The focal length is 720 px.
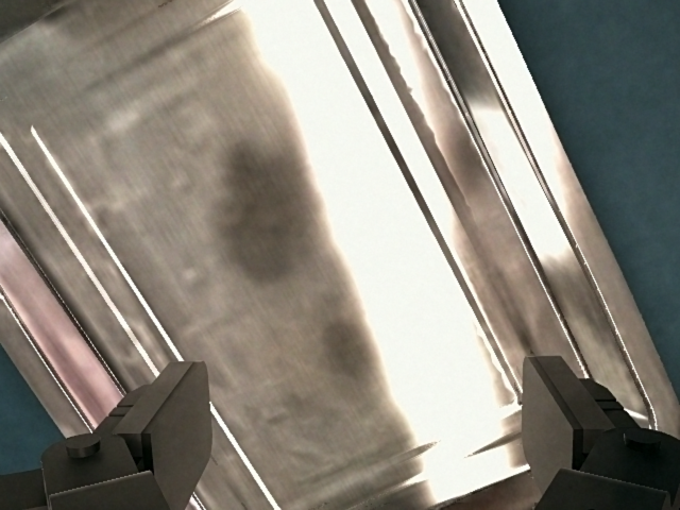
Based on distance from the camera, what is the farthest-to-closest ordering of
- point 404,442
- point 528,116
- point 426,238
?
point 404,442 > point 426,238 > point 528,116

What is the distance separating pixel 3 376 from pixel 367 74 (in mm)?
162

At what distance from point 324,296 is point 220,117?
6.6 centimetres

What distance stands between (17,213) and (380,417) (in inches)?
5.44

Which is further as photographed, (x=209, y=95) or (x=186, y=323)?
(x=186, y=323)

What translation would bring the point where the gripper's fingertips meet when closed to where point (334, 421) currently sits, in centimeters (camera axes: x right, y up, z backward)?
(-0.7, -2.7, -9.9)

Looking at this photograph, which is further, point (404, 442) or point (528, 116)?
point (404, 442)

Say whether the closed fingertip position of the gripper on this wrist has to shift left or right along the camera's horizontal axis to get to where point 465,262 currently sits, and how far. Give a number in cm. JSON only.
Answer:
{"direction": "right", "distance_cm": 3.6}

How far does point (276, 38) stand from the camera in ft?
0.701

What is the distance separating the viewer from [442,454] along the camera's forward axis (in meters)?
0.253

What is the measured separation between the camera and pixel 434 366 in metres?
0.244

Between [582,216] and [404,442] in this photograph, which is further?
[404,442]

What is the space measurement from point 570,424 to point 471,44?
0.418ft

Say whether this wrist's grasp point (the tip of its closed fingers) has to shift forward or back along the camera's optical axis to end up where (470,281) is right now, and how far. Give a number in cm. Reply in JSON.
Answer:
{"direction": "forward", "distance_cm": 8.3}

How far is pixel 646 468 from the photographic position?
9.7 cm

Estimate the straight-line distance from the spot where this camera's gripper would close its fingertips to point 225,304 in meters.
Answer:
0.099

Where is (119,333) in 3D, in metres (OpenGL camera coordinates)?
(-0.074, -0.026, -0.242)

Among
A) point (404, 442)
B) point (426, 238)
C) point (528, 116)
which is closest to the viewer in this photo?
point (528, 116)

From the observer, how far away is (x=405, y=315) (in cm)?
23.9

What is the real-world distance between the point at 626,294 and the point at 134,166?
158 mm

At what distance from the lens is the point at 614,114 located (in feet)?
0.727

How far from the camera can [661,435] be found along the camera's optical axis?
106 millimetres

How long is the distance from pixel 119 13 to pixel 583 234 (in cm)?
15.4

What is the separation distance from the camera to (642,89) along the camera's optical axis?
0.219 metres

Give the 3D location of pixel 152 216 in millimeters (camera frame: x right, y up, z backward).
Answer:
(-60, 12, -230)

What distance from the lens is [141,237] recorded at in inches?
9.14

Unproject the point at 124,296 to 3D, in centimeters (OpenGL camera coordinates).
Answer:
(-7.1, -1.4, -23.8)
